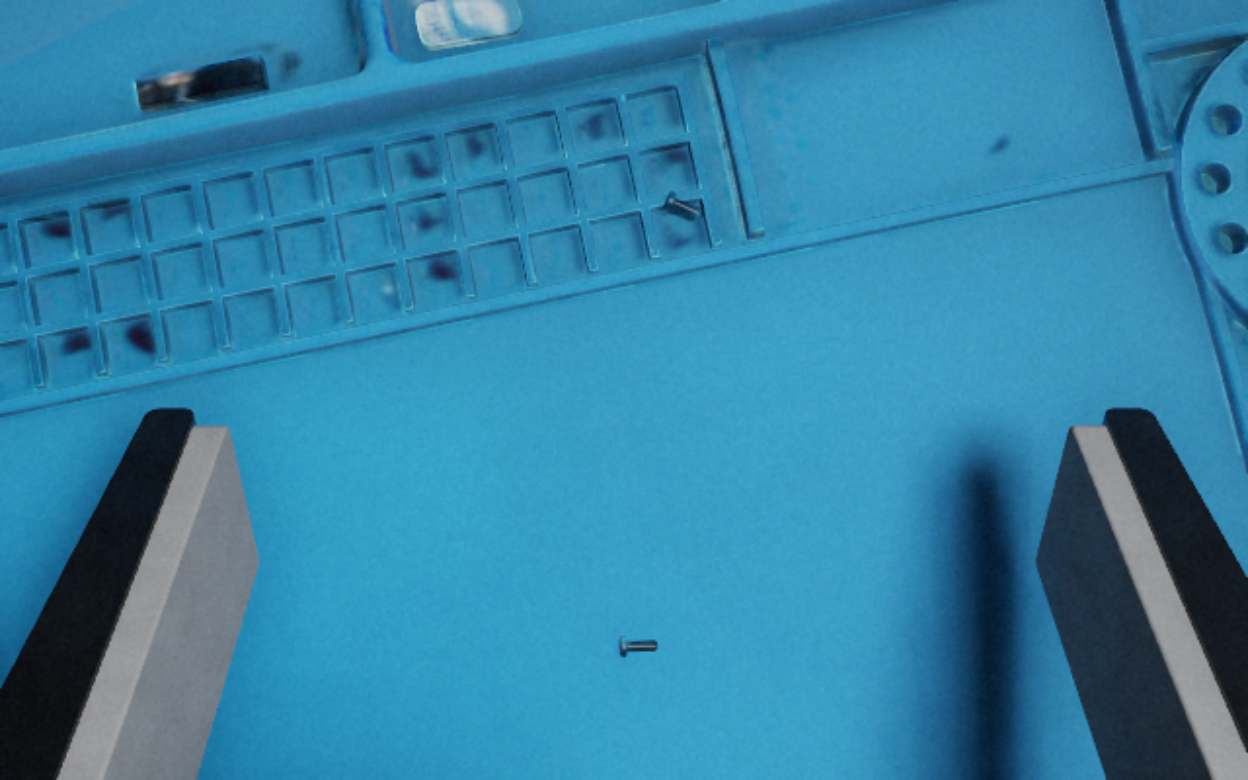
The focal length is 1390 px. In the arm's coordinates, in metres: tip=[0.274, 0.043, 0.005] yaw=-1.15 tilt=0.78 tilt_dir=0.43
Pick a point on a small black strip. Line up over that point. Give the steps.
Small black strip: at (250, 69)
Where the gripper would land: (645, 506)
Offset right in the picture ≈ -0.045 m
Offset up in the picture ≈ 0.051 m
Picture right, in the arm's axes = (cos(yaw), sin(yaw)) = (cos(-1.15), sin(-1.15)) = (0.408, -0.913)
Picture up, in the arm's axes = (-sin(yaw), cos(yaw)) = (0.913, 0.408)
Move = offset right · picture right + offset up · picture up = -0.045 · (0.408, -0.913) + 0.051 · (0.913, 0.408) = (0.028, 0.062) m
New position = tip + move = (0.274, 0.043) + (0.028, 0.062) = (0.302, 0.105) m
Distance to move = √(0.028² + 0.062²) = 0.068 m
Already lined up (within 0.02 m)? 0.068 ≥ 0.02, so no
